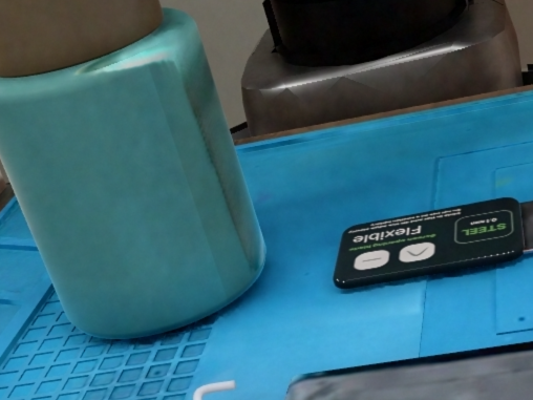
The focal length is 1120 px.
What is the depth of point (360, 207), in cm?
35.6
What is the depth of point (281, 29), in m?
0.528
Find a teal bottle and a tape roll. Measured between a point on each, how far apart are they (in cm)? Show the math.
Teal bottle: at (150, 222), depth ≈ 29.3 cm
Tape roll: at (108, 2), depth ≈ 27.8 cm
Difference across the image ≈ 5.5 cm
Depth difference = 29.3 − 27.8 = 1.5 cm
Distance = √(difference across the image² + depth difference²) = √(5.5² + 1.5²) = 5.7 cm
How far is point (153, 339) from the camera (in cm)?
31.2
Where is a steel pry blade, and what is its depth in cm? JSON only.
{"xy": [488, 233], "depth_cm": 31.0}
